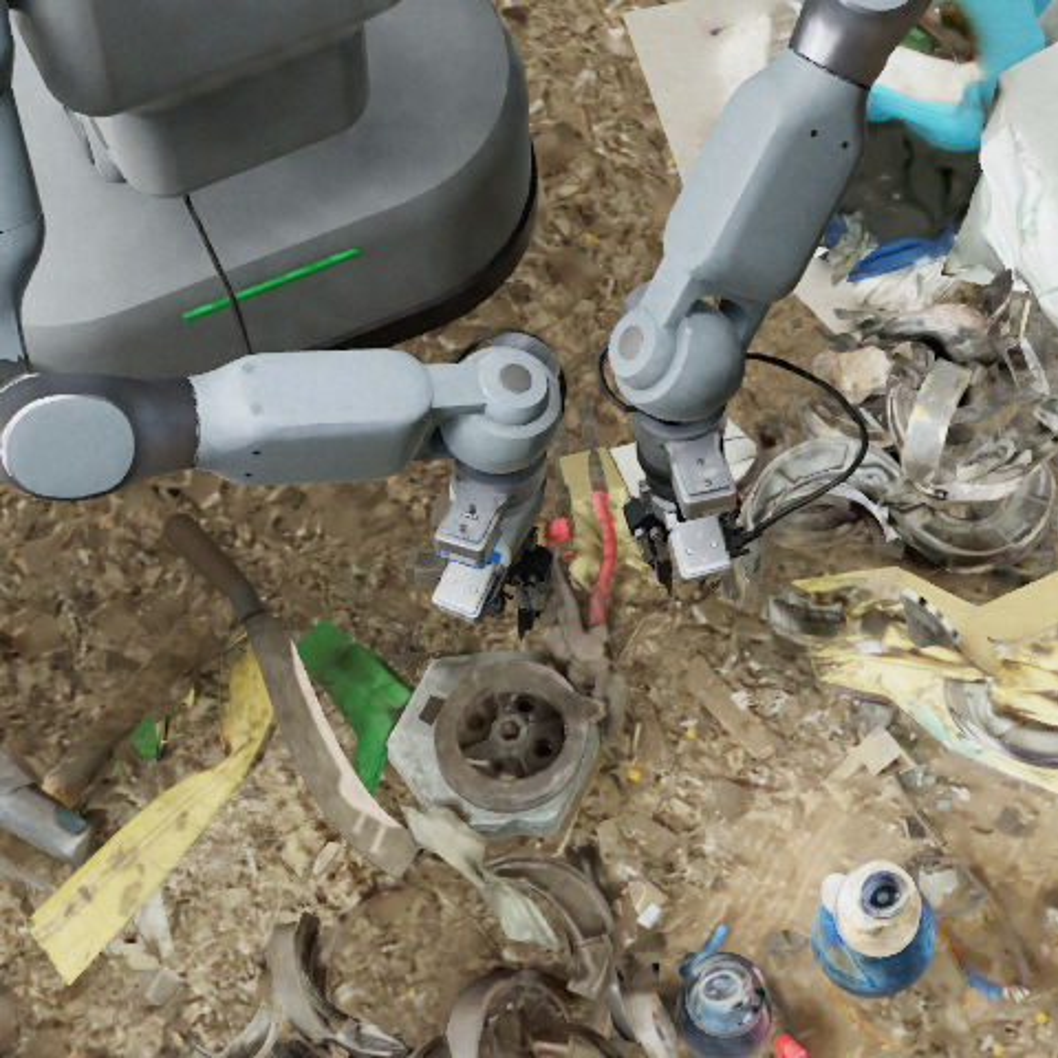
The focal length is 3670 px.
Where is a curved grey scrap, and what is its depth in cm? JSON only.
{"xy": [1010, 532], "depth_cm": 317.1}
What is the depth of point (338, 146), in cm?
310.3
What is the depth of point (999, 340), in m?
3.212
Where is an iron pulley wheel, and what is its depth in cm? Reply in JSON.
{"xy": [523, 715], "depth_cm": 309.8}
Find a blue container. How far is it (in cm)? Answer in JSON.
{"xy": [869, 924], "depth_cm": 296.0}
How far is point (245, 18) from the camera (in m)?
2.687
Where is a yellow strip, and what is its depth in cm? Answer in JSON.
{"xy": [142, 869], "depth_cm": 307.4}
